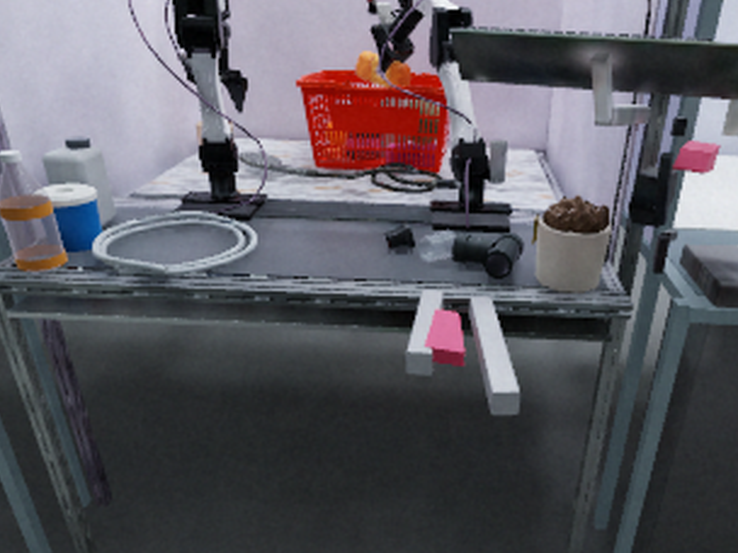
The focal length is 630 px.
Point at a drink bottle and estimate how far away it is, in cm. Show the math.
Pixel: (30, 217)
Edges: (12, 163), (43, 271)
Size in pixels = √((43 − 12)² + (271 − 163)²) = 112 px
True size ≈ 19.5 cm
Depth = focal length × true size / size in pixels = 630 × 19.5 / 112 = 109.7 cm
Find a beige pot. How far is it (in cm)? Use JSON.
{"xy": [561, 270], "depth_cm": 116.7}
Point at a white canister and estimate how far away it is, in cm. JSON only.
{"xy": [83, 163], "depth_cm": 132.4}
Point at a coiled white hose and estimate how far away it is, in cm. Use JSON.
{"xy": [171, 224], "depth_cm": 142.5}
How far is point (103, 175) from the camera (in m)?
1.40
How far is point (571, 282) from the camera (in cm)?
117.9
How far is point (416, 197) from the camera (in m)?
1.68
